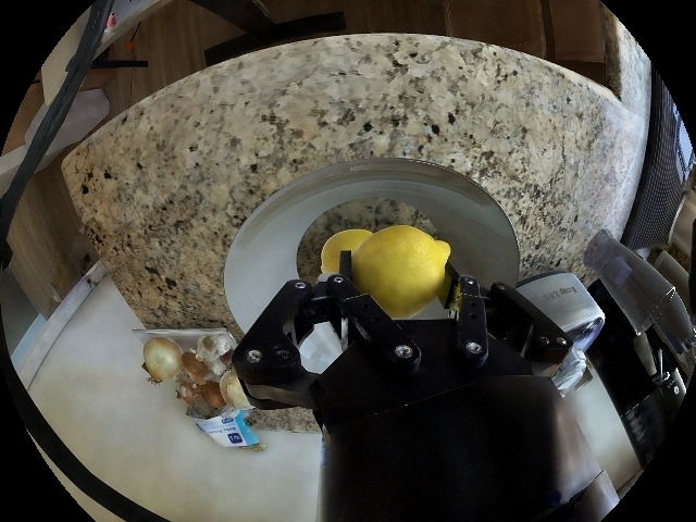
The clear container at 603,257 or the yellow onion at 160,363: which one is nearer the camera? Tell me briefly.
The clear container.
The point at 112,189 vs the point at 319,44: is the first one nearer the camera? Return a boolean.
False
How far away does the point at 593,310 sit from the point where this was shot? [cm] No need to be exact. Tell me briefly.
About 23 cm from the camera.
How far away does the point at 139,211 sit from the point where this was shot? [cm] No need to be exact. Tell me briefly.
It's roughly 26 cm from the lens.
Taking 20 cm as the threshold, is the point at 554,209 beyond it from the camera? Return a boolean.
True
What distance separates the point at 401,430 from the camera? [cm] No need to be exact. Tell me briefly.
Close to 4 cm.
